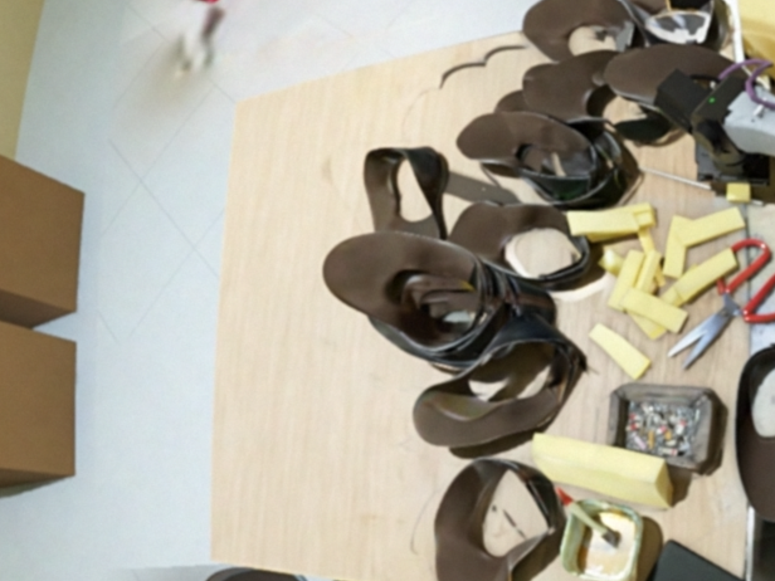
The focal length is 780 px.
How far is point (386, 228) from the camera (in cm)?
126.1
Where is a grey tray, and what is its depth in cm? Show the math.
Pixel: (700, 435)
Endpoints: (607, 418), (724, 434)
Span in the image = √((724 - 607)² + (434 - 418)²) = 118 px
Actual span ≈ 16.1 cm
Depth = focal length · actual span / span in the image = 780 · 16.1 / 118 = 106.4 cm
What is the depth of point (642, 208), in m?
1.080
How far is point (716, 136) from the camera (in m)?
0.803
